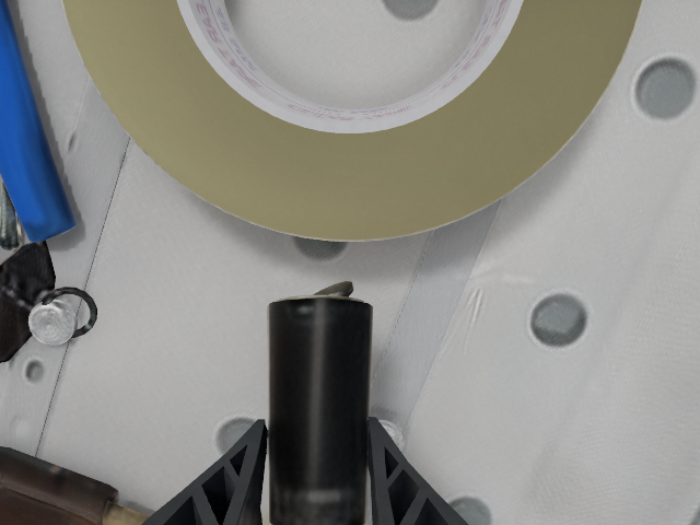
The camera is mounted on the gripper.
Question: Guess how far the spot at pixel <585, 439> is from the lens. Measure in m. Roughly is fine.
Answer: Approx. 0.25 metres.

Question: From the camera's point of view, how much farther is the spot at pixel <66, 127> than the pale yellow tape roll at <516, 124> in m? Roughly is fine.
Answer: Approx. 0.05 metres.

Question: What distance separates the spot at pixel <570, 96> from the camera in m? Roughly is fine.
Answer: Approx. 0.18 metres.

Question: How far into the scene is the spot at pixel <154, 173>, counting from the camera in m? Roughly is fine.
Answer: Approx. 0.24 metres.

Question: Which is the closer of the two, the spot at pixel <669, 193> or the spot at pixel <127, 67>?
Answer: The spot at pixel <127, 67>.

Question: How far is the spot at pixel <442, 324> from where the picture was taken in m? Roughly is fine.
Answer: Approx. 0.25 metres.

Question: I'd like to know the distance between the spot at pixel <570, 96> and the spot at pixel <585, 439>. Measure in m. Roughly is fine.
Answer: Approx. 0.12 metres.

